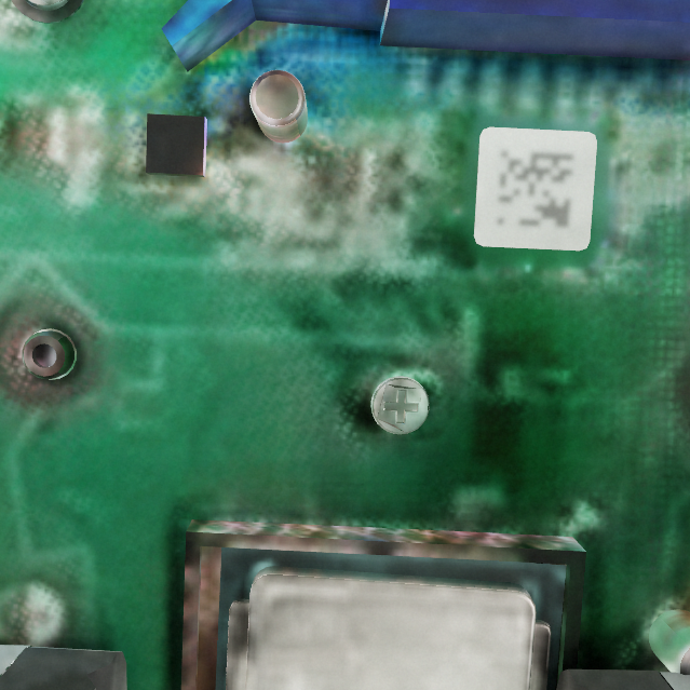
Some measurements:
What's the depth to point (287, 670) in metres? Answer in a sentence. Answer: The camera sees point (287, 670) at a depth of 0.083m.
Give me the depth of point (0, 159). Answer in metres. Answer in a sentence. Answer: In camera coordinates, point (0, 159) has a depth of 0.085m.
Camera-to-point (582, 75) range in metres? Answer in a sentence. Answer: The range from the camera to point (582, 75) is 0.085m.
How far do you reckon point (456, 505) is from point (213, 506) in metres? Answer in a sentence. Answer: Measured point to point, point (456, 505) and point (213, 506) are 0.027m apart.
